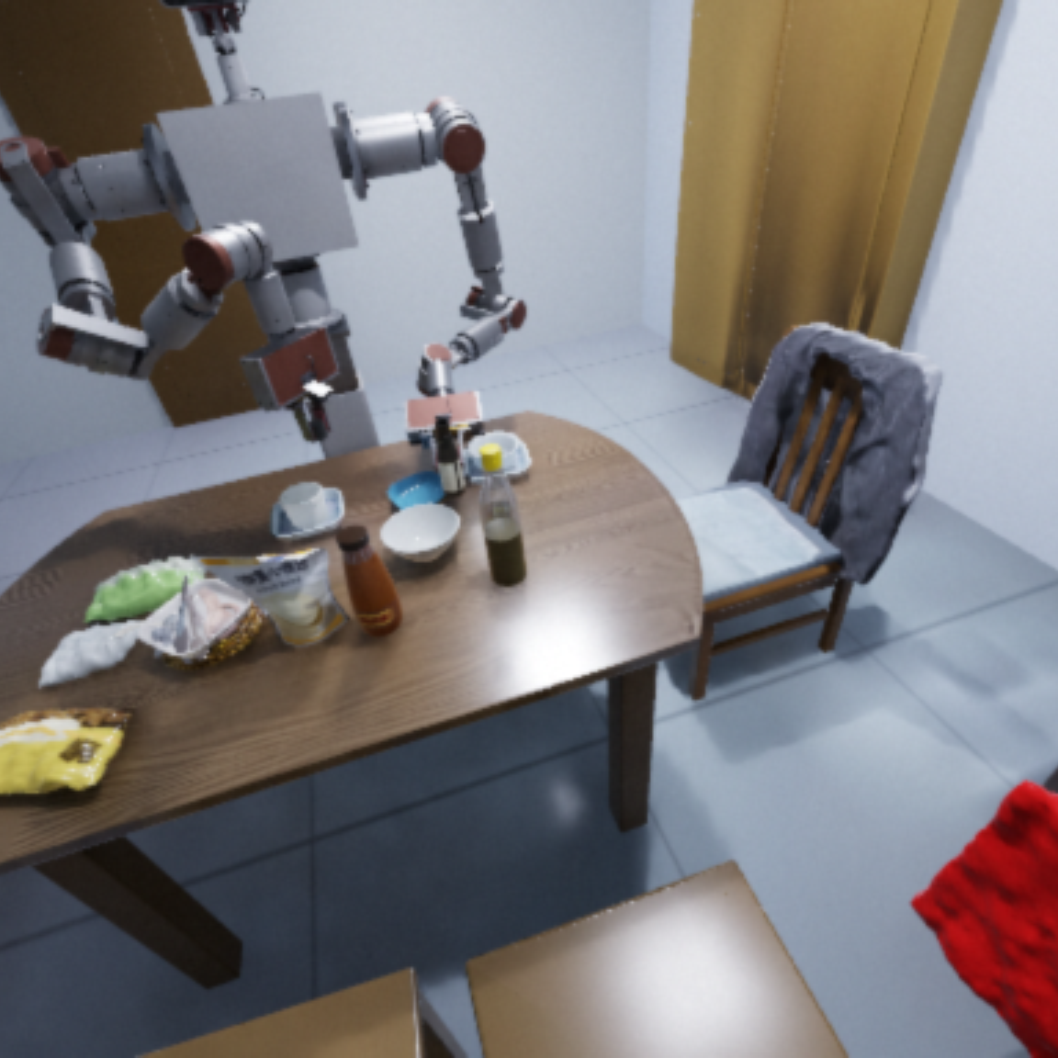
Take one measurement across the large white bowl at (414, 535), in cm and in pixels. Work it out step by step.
Actual size ~ 14.0 cm
Edge pixels: (380, 533), (456, 533)
Size in pixels = 456 - 380 = 76 px
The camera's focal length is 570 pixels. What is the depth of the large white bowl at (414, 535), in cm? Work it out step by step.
Depth = focal length * actual size / size in pixels = 570 * 14.0 / 76 = 105.0 cm
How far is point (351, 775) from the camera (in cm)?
153.0
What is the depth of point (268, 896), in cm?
131.2
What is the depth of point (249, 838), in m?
1.424
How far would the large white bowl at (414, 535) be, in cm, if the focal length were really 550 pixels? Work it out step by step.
Depth = focal length * actual size / size in pixels = 550 * 14.0 / 76 = 101.3 cm
